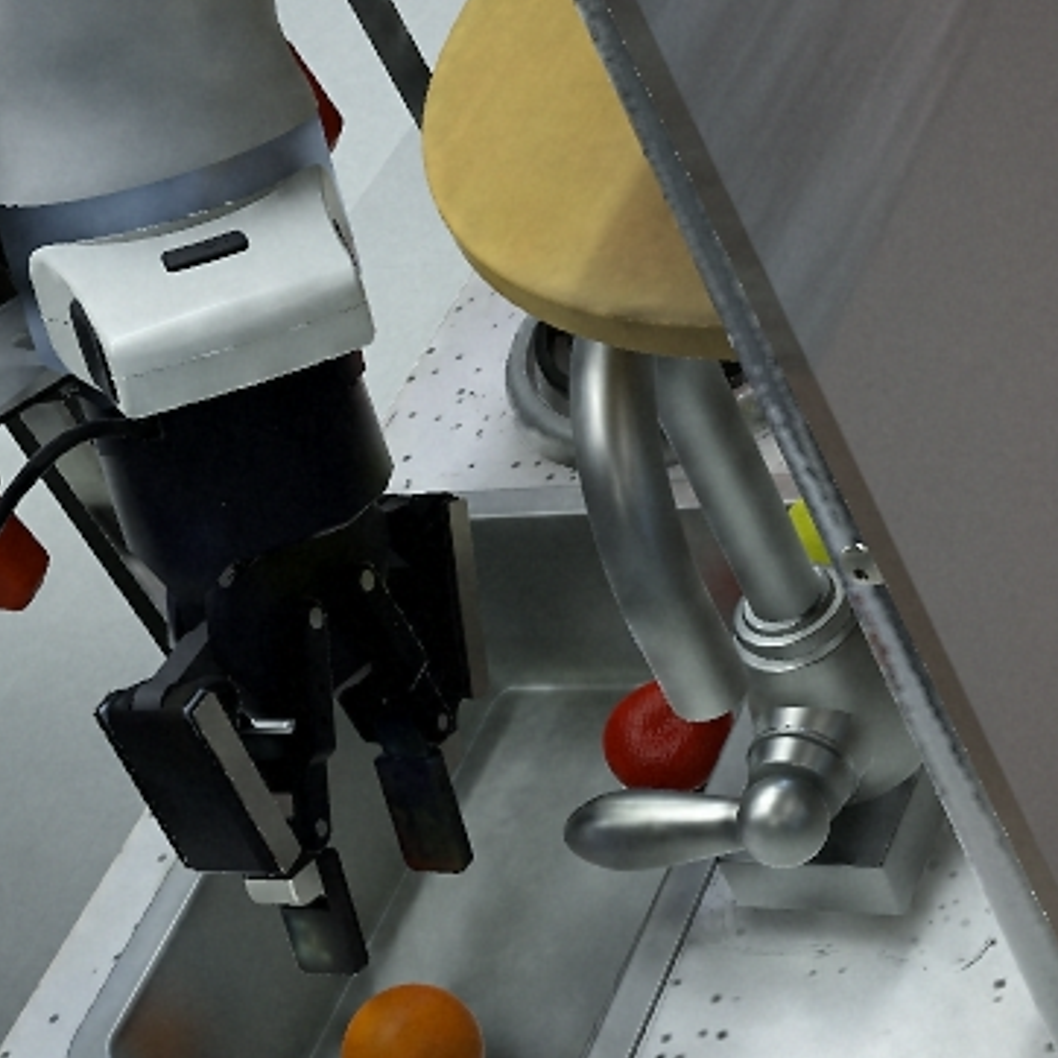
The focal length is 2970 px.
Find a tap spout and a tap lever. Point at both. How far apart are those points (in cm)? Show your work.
Tap spout: pixel (638, 472), depth ≈ 64.0 cm
Tap lever: pixel (805, 775), depth ≈ 75.2 cm
Offset across the image ≈ 8.4 cm
Depth offset = 75.2 - 64.0 = 11.2 cm
Straight-line distance = sqrt(offset across the image^2 + depth offset^2) = sqrt(8.4^2 + 11.2^2) = 14.0 cm
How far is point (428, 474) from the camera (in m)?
1.001
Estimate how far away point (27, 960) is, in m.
1.843
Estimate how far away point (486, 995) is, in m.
0.908
